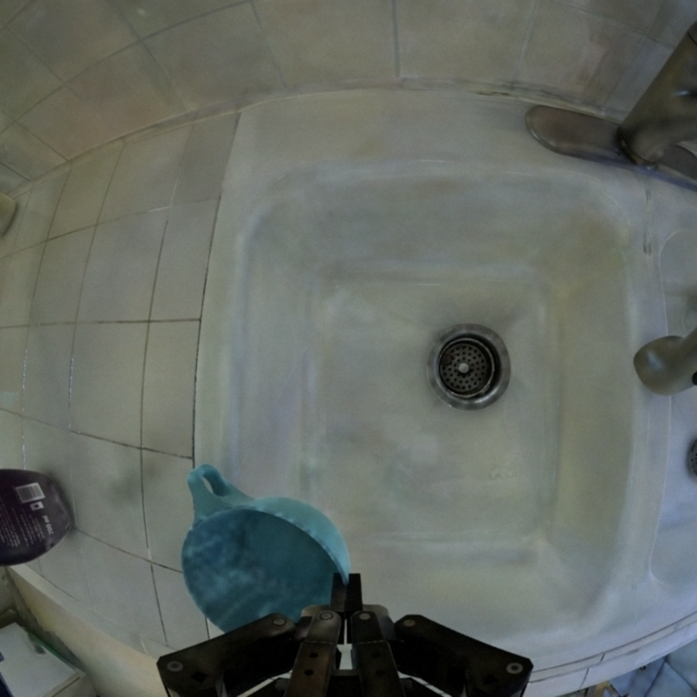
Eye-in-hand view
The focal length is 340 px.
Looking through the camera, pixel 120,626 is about 23.3 cm away.
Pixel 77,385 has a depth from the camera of 27.2 cm.
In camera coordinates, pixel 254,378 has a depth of 28.8 cm.
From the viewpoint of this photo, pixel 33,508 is 21.2 cm away.
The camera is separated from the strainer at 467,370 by 46.5 cm.
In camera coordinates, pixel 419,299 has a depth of 44.1 cm.
